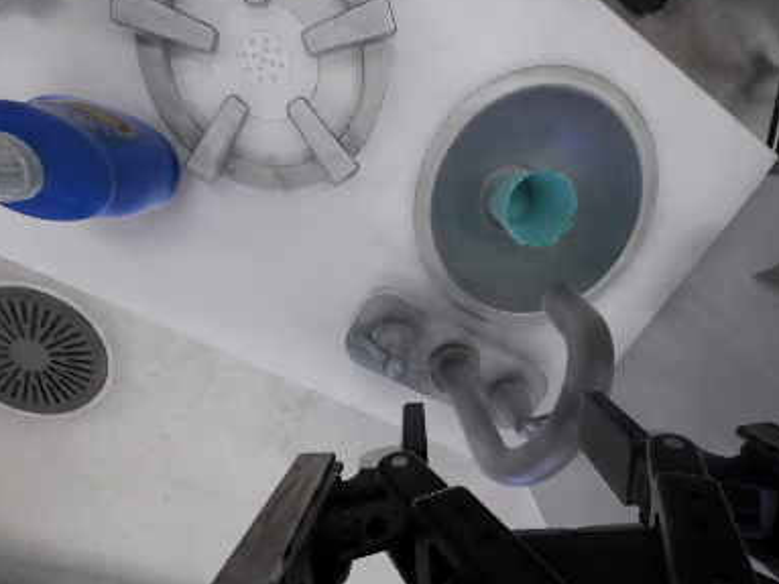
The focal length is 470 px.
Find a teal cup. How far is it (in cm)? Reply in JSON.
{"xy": [521, 202], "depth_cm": 37.0}
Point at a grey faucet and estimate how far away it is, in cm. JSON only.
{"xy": [588, 373], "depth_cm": 19.4}
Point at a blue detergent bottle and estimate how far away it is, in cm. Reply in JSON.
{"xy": [135, 163], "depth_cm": 22.2}
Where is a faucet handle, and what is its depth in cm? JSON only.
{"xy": [385, 342], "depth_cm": 29.8}
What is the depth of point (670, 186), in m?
0.320
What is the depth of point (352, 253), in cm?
31.5
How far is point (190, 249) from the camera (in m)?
0.303
